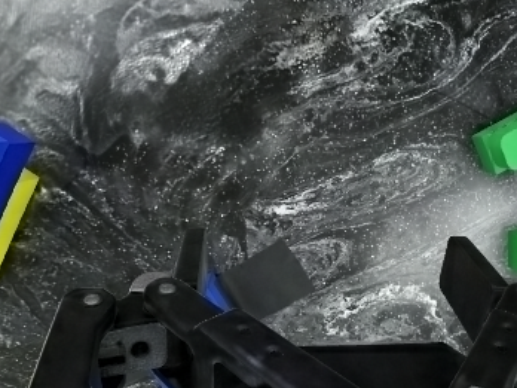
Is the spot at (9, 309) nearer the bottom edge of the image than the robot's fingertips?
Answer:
Yes.
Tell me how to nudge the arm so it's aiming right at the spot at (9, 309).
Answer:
Move the gripper 227 millimeters left and 141 millimeters down.
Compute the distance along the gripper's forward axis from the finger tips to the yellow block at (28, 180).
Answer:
I'd say 152 millimeters.
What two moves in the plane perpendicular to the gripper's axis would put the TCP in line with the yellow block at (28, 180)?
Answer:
The alignment correction needed for the yellow block at (28, 180) in gripper coordinates is 189 millimeters left and 29 millimeters down.
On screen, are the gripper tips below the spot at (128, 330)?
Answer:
No.
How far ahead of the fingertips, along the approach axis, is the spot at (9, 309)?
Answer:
The spot at (9, 309): 144 millimeters.
